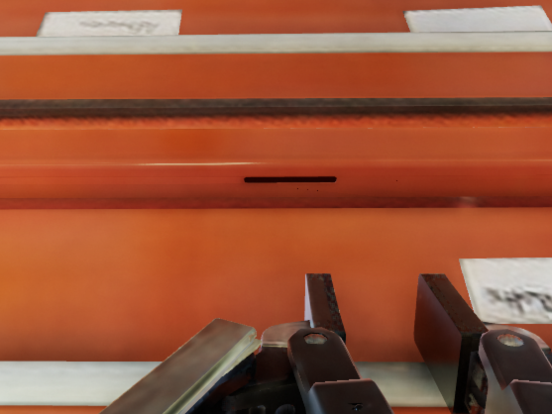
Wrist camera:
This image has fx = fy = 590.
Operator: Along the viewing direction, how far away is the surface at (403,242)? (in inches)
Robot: 8.4 inches
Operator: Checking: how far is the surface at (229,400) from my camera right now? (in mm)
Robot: 114 millimetres
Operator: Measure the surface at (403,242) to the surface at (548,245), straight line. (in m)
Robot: 0.051 metres
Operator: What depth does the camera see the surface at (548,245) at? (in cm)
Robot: 21.4 centimetres
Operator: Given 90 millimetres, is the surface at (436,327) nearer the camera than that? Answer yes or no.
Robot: No
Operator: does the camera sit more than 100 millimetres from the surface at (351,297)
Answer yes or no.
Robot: Yes
